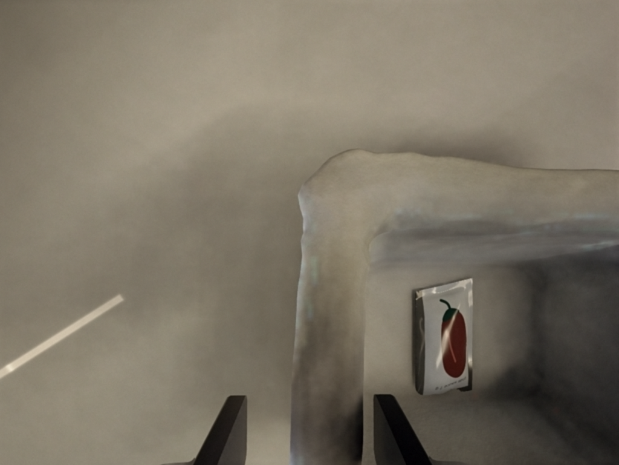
Operator: Determine whether the surface at [385, 274] is located at a distance greater than 300 mm from the camera.
1: No
2: Yes
Robot: 1: No
Operator: How far is the surface at [137, 8] from me, looking through this camera?
1: 95 mm
2: 161 mm
Robot: 2: 161 mm
Operator: Estimate the distance between the camera and the small packet at pixel [433, 348].
1: 357 mm
2: 170 mm
Robot: 2: 170 mm
Operator: Next, the distance between the surface at [137, 8] and the small packet at pixel [433, 348].
1: 115 mm
2: 56 mm
3: 237 mm
4: 27 mm
Robot: 3: 237 mm
